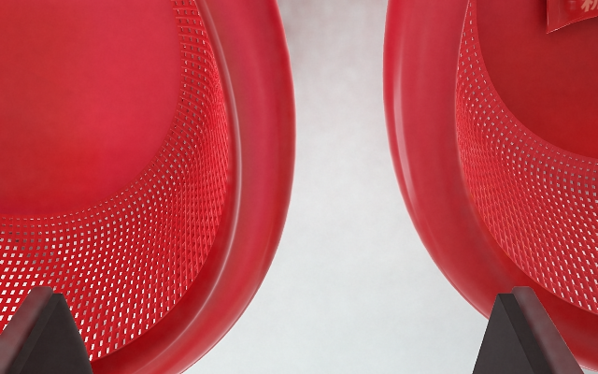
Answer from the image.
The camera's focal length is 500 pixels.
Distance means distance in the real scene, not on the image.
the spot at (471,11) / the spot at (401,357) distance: 29.1 cm.
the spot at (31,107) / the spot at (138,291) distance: 12.3 cm.
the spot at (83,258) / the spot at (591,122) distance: 31.8 cm.
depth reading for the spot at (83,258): 31.2 cm.
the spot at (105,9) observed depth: 25.5 cm.
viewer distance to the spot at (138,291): 26.4 cm.
